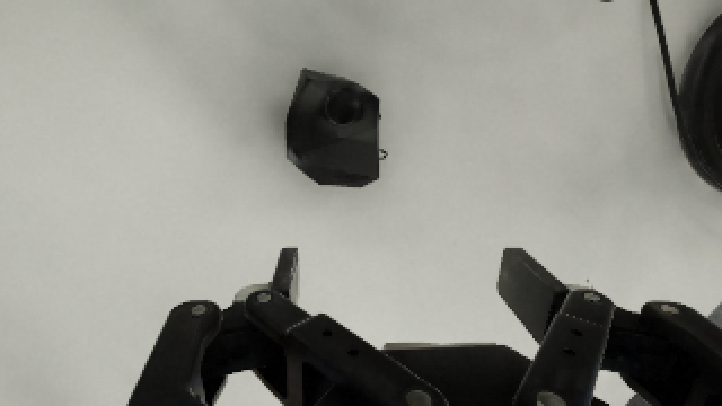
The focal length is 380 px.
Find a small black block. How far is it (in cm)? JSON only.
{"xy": [339, 143], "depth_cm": 22.5}
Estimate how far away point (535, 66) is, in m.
0.272
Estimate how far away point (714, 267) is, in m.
0.308
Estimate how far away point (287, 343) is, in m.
0.098
